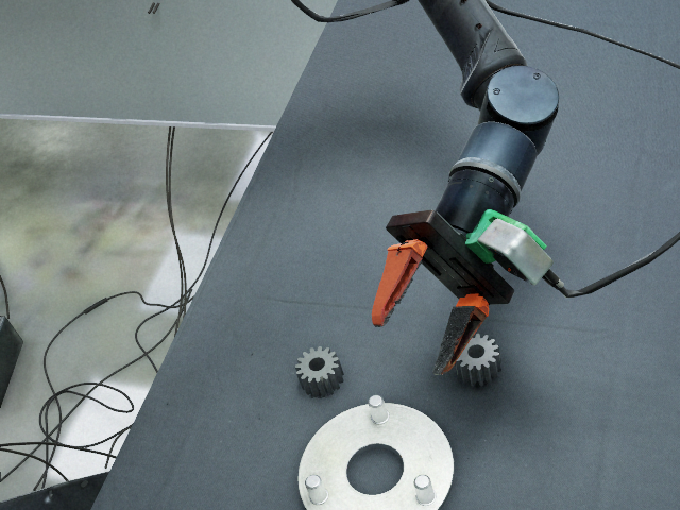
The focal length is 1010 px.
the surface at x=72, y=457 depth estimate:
207.9 centimetres.
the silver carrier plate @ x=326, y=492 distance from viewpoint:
86.7 centimetres.
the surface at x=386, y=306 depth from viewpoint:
76.1 centimetres.
